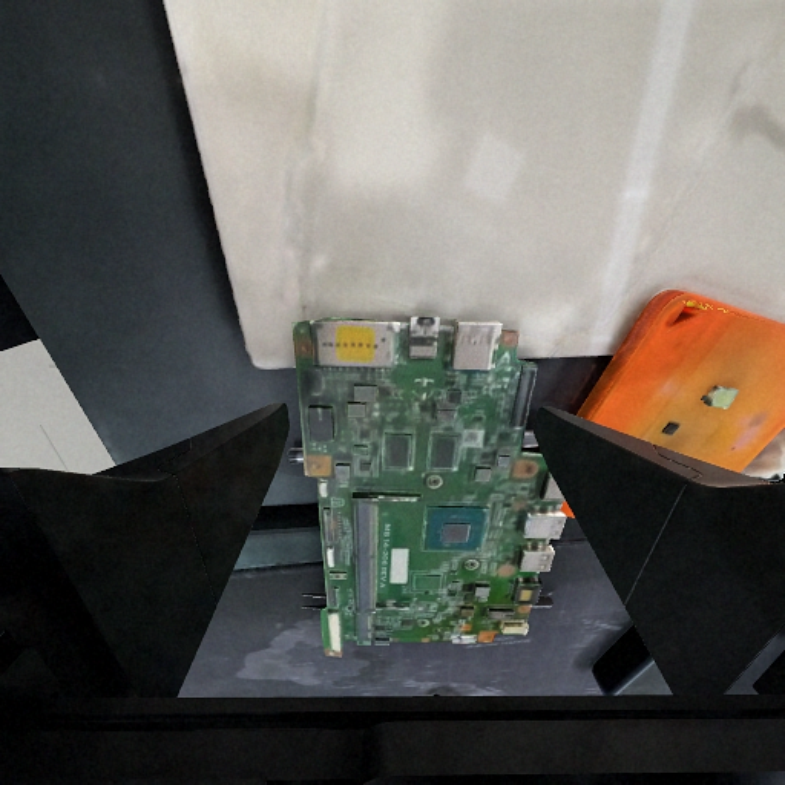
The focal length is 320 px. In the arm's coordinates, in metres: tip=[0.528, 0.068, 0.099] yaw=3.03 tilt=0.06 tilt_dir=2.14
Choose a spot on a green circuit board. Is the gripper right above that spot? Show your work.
Green circuit board: at (463, 509)
Spot straight below the gripper: (410, 406)
Offset right in the image ≈ 0.026 m
Offset up in the image ≈ -0.049 m
Image right, in the arm's axes = (cos(yaw), sin(yaw)) = (cos(3.03), sin(3.03)) = (-0.994, 0.111)
Image up, in the arm's axes = (-sin(yaw), cos(yaw)) = (-0.111, -0.994)
Move = offset right × image right + offset up × image up = 0.026 × (-0.994, 0.111) + (-0.049) × (-0.111, -0.994) = (-0.020, 0.052) m
Goal = tip + move = (0.528, 0.068) + (-0.020, 0.052) = (0.508, 0.120) m
Distance to move = √((-0.020)² + 0.052²) = 0.056 m
Lined up (within 0.02 m)? 0.056 ≥ 0.02, so no
